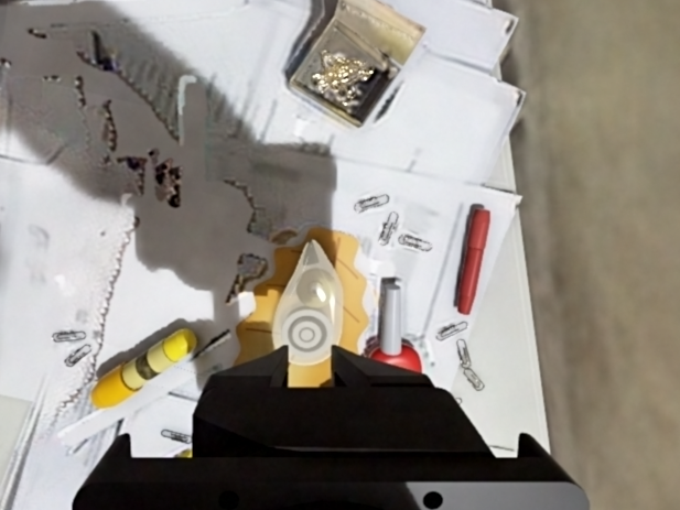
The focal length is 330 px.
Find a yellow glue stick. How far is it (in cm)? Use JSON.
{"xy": [173, 349], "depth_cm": 20.6}
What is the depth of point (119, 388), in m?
0.207
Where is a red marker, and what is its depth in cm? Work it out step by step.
Position in the image: (470, 281)
Edges: (462, 313), (482, 209)
Size in the image = sqrt((482 - 462)^2 + (313 - 209)^2) = 106 px
True size ≈ 6.8 cm
Distance = focal length * true size / size in the image = 330 * 6.8 / 106 = 21.2 cm
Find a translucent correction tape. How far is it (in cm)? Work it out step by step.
Position in the image: (320, 325)
Edges: (284, 292), (342, 319)
Size in the image = sqrt((342 - 284)^2 + (319 - 292)^2) = 64 px
True size ≈ 4.0 cm
Distance = focal length * true size / size in the image = 330 * 4.0 / 64 = 20.6 cm
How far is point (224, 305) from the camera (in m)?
0.221
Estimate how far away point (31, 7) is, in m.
0.190
